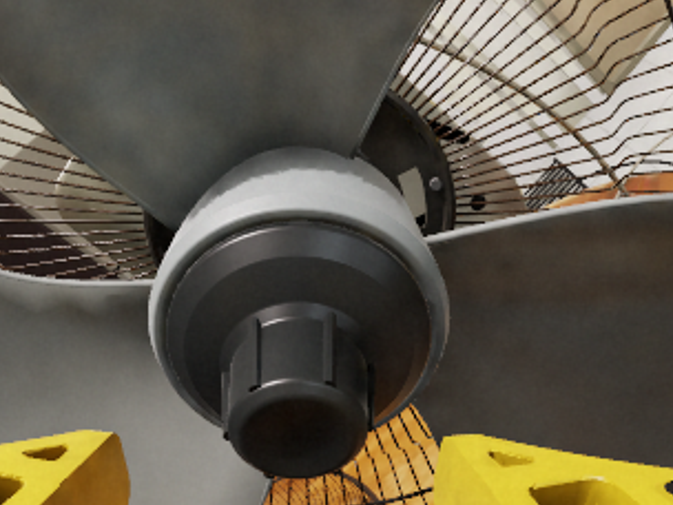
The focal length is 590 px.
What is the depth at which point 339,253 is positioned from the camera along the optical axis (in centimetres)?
11.3

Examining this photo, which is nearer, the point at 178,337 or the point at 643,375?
the point at 178,337

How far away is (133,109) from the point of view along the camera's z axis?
0.125m

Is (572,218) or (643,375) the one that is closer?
(572,218)

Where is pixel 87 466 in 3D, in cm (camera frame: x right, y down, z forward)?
(-3.3, 3.0, 7.1)

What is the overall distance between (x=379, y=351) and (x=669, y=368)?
0.394ft

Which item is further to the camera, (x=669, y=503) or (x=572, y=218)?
(x=572, y=218)

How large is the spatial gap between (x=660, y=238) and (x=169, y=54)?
0.133m

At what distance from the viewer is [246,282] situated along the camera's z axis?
0.112 metres

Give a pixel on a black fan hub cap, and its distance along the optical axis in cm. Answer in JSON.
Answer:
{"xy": [311, 342], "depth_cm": 10.5}

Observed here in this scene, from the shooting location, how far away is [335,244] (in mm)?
113

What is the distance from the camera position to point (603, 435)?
193 millimetres

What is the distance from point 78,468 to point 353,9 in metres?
0.113

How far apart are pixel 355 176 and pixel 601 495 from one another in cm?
8.9

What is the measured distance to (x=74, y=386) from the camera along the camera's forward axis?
6.80 inches

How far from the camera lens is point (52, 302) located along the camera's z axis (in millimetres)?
160

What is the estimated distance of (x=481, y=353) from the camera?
0.579 ft

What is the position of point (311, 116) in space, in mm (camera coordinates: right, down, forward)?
(-6, -34, 142)
